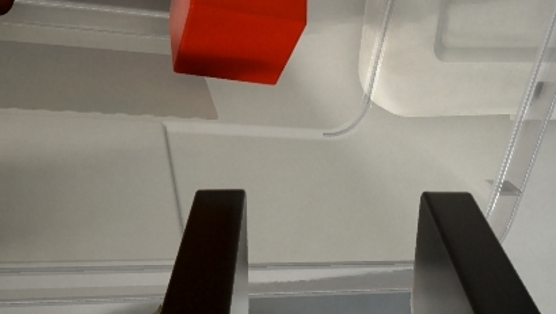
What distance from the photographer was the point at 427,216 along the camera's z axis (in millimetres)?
84

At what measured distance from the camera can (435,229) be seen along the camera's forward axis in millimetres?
79

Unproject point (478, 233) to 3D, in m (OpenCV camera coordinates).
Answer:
(0.025, 0.010, 0.077)

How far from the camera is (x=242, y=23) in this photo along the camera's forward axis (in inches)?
6.54

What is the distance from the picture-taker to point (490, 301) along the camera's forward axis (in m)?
0.064

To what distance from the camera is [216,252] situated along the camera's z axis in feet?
0.238

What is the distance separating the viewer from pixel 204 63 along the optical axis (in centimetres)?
17.9

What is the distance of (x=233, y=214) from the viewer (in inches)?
3.19

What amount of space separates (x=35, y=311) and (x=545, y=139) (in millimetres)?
226

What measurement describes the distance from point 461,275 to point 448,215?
14 mm

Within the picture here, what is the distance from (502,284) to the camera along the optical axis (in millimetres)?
67

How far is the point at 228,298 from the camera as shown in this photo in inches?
2.53

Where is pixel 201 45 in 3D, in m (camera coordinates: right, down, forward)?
(-0.021, -0.031, 0.173)

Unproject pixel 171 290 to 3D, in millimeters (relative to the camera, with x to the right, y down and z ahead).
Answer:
(-11, 14, 66)
